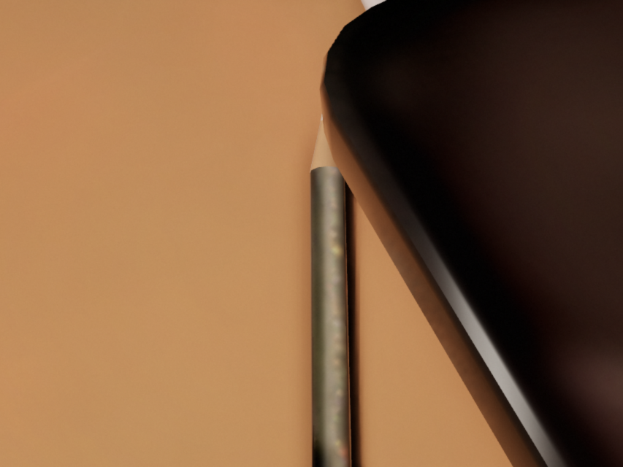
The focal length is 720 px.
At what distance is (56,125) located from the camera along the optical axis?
16.4 centimetres

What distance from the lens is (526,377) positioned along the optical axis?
0.224ft

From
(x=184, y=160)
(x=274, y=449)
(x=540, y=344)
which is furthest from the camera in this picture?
(x=184, y=160)

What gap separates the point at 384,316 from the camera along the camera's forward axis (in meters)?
0.147

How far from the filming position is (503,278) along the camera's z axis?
0.236 ft

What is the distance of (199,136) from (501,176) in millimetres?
98

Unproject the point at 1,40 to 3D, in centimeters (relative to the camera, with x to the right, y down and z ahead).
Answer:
(-7.3, -4.5, 17.2)

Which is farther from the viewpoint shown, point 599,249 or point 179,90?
point 179,90

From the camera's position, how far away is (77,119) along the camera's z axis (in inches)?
6.47

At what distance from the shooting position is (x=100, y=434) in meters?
0.142

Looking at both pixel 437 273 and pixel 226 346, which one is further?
pixel 226 346

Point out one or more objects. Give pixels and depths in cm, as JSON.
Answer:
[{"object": "short grey pencil", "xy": [325, 223], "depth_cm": 14.5}]

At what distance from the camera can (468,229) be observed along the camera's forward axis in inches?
2.91

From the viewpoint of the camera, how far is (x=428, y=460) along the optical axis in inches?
5.41

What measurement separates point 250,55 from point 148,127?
2.9 centimetres

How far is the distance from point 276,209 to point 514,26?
8.1cm

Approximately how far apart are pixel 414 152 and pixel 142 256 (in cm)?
9.0

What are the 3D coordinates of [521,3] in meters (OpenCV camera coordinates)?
(0.024, -0.027, 0.083)
